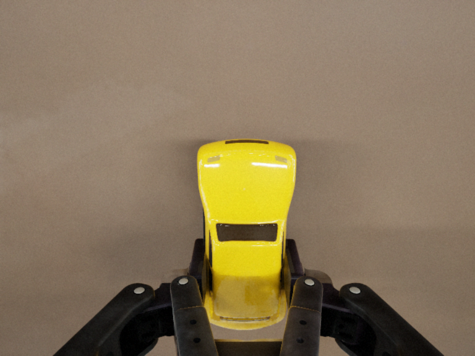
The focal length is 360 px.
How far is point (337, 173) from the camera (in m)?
0.244
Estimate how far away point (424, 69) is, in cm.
22.2
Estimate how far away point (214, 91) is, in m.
0.222
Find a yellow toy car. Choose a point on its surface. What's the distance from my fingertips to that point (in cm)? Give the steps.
Where the fingertips would meet: pixel (244, 252), depth ≈ 20.2 cm
Yellow toy car: pixel (261, 180), depth ≈ 16.4 cm
Forward = object depth − fingertip depth = 16.4 − 20.2 = -3.8 cm
Right of the fingertips ≈ 0.7 cm
Down from the fingertips ≈ -4.1 cm
Distance = √(forward² + right² + down²) = √((-3.8)² + 0.7² + (-4.1)²) = 5.6 cm
